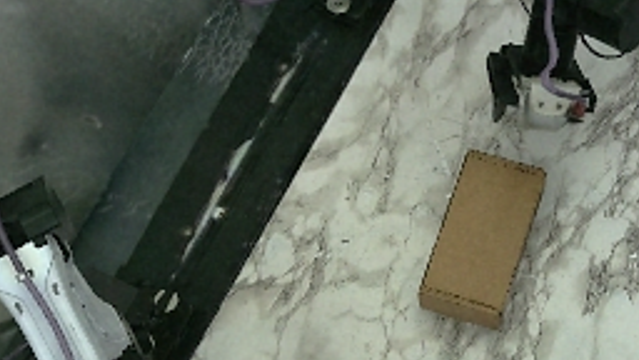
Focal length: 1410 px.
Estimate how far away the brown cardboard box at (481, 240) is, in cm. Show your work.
Real size: about 19.0 cm
Opposite edges: (456, 319), (507, 160)
Size in the image = sqrt((507 - 456)^2 + (319 - 160)^2) = 167 px
Distance from the camera = focal length * real size / size in the image = 1410 * 19.0 / 167 = 160.4 cm
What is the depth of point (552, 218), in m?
1.630
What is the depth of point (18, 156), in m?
1.733
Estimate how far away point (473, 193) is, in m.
1.597
